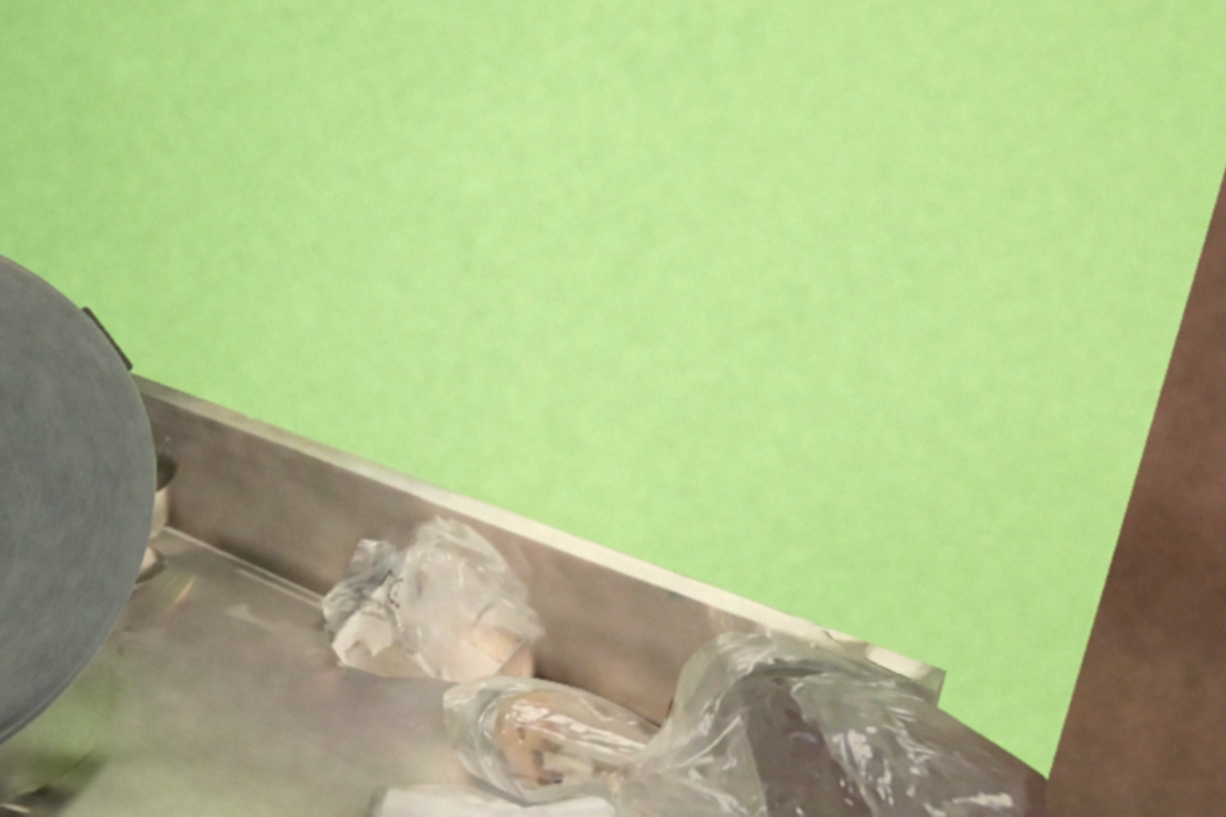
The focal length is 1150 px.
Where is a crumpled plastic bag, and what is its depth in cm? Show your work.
Location: (387, 616)
Endpoints: (328, 632), (507, 587)
Apparent size = √((507 − 328)² + (632 − 587)²) = 185 px
Actual size ≈ 16.7 cm
Distance from the camera = focal length × actual size ÷ apparent size = 1150 × 16.7 ÷ 185 = 103.8 cm
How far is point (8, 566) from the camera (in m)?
0.983
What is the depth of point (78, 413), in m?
0.887
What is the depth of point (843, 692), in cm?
80.0
